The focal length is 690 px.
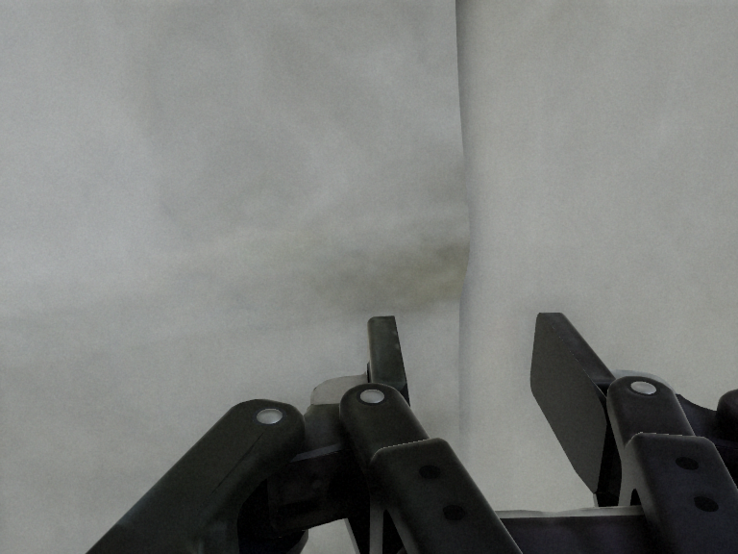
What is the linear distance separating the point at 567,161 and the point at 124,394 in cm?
14.1

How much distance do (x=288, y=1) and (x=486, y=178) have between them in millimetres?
69

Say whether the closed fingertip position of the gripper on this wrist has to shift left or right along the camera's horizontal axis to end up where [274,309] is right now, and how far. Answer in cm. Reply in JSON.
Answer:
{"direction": "left", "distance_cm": 4.9}

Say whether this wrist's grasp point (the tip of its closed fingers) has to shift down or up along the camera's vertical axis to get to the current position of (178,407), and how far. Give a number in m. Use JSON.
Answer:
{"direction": "down", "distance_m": 0.020}

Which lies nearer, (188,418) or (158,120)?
(158,120)

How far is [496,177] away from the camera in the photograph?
0.19 m

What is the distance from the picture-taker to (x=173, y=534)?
0.09 meters

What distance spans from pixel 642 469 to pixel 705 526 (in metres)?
0.01

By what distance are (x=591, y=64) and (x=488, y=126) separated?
31mm

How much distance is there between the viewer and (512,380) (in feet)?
0.69

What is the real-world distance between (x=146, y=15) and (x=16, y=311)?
0.09 meters

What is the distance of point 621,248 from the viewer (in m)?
0.20

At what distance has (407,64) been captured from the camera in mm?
160

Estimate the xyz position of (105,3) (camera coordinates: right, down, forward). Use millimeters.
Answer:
(-64, -66, 167)

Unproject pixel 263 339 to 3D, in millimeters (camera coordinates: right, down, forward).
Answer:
(-30, 18, 193)

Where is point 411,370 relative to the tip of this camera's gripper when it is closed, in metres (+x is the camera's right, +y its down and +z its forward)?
(-0.011, 0.009, 0.028)

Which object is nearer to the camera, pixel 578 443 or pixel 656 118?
pixel 578 443

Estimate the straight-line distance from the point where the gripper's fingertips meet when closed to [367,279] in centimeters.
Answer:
3.1

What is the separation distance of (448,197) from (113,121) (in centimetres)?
8.8

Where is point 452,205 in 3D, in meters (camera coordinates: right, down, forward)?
(0.020, -0.017, 0.167)

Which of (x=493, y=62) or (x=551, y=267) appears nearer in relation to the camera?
(x=493, y=62)

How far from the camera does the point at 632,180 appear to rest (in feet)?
0.63

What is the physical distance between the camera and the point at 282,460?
11.3 cm

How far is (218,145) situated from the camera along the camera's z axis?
0.17 metres

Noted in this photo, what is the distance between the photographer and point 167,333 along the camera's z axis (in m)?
0.19

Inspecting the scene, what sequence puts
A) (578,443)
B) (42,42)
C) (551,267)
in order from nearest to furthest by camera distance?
(578,443), (42,42), (551,267)

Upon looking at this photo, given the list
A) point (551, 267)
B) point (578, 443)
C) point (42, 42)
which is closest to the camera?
point (578, 443)
